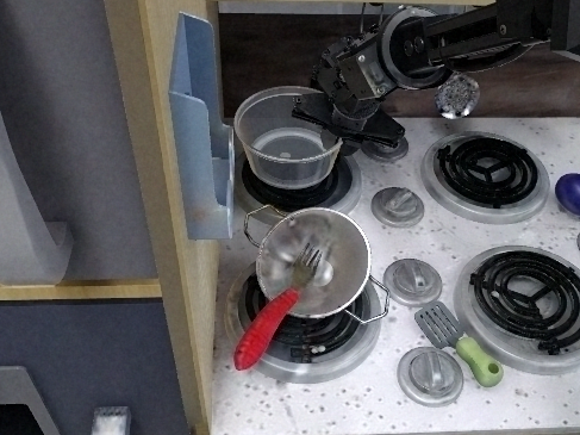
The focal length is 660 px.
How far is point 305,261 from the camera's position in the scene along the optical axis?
57.0cm

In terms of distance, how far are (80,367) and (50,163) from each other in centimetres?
18.4

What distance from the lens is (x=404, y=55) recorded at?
14.95 inches

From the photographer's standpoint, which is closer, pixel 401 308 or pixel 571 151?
pixel 401 308

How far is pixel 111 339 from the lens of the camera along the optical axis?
41.8 cm

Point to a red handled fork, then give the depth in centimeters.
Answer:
(274,314), 51.9 centimeters

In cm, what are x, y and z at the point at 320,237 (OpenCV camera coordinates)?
(2.7, 1.8, 57.8)

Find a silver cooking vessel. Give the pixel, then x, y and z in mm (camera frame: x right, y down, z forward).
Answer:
(343, 261), at (47, 38, 570)

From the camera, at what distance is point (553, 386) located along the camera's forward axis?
53.3cm

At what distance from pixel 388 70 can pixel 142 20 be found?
0.621ft

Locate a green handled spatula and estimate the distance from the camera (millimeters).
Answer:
(476,361), 526 millimeters

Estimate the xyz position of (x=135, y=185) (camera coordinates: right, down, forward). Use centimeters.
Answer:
(-7.5, -1.6, 32.0)

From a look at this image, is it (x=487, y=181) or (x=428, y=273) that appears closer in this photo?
(x=428, y=273)

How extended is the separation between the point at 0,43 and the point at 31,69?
0.049ft

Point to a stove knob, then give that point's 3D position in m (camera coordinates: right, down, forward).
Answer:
(428,364), at (0.111, 0.117, 0.523)

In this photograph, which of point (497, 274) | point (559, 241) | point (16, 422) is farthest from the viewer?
point (559, 241)

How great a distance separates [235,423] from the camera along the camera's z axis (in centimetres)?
50.6

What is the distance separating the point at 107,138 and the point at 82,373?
212 millimetres

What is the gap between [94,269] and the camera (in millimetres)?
367

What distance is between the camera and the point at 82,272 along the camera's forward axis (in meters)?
0.368

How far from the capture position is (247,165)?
677mm
